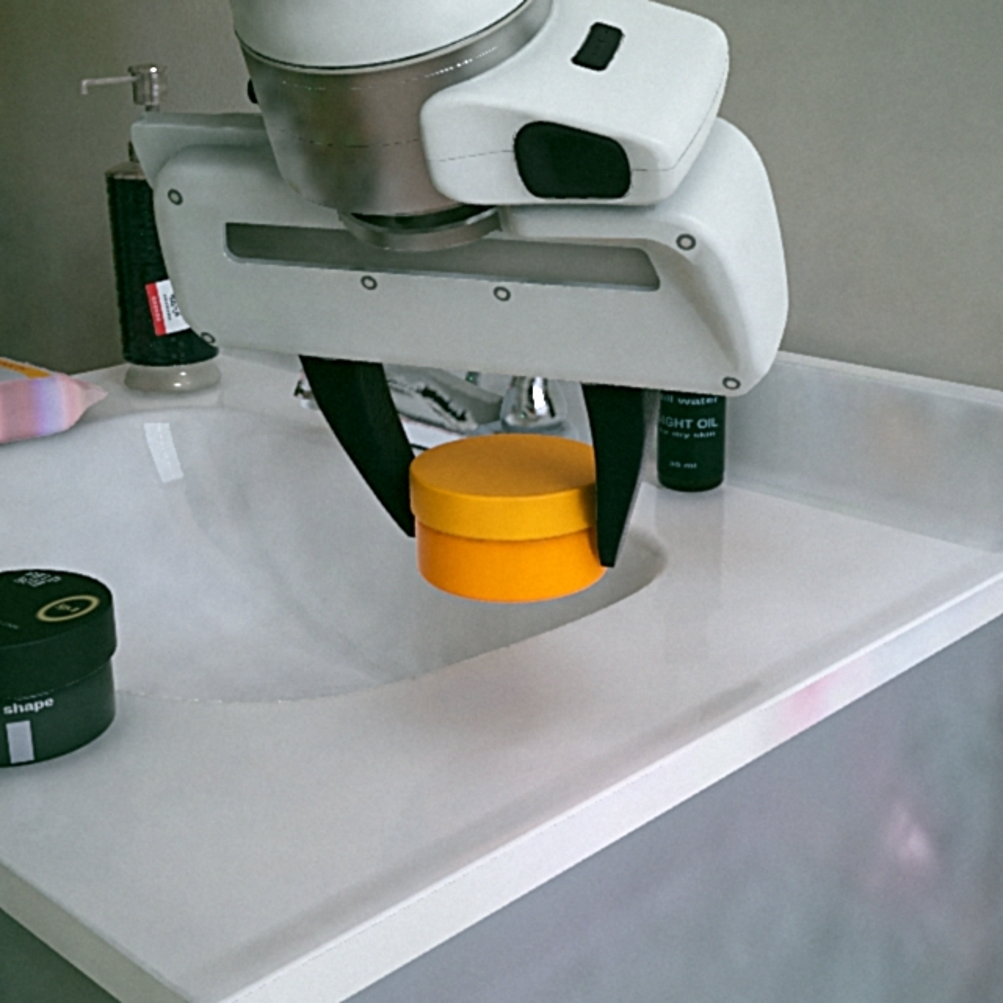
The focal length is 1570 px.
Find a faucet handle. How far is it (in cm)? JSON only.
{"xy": [535, 414], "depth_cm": 82.6}
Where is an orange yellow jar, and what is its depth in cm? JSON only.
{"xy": [579, 558], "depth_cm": 55.3}
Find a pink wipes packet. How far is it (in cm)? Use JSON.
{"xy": [43, 398], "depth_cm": 90.9}
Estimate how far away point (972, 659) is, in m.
0.69
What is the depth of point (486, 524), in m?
0.54
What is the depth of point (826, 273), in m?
0.79
